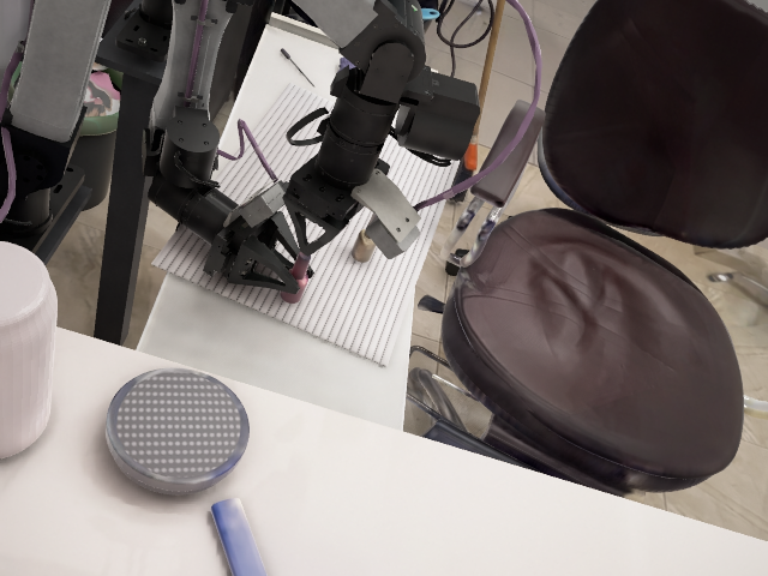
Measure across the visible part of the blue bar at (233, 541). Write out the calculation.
Physical size ≈ 2.3 cm
Endpoints: (222, 545), (253, 535)
Apparent size = √((253 - 222)² + (545 - 535)²) = 33 px
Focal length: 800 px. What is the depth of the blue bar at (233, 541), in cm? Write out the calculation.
Depth = focal length · physical size / apparent size = 800 · 2.3 / 33 = 55.8 cm
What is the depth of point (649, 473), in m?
1.115
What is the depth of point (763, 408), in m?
1.274
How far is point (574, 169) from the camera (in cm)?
133.0
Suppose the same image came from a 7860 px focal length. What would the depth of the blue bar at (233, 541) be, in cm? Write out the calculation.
Depth = focal length · physical size / apparent size = 7860 · 2.3 / 33 = 547.8 cm
